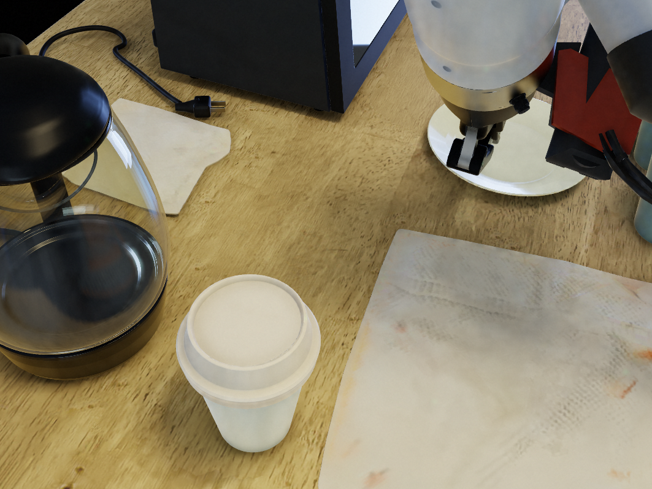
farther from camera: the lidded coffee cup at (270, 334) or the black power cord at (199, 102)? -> black power cord
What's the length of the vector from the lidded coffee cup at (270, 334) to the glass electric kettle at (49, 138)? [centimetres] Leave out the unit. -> 17.4
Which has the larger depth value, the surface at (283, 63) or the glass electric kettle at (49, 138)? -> surface at (283, 63)
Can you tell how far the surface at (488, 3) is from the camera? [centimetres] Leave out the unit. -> 32.8
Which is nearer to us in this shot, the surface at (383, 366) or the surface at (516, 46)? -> surface at (516, 46)
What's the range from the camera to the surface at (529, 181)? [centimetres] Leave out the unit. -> 71.9
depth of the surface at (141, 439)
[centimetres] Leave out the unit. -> 51.6
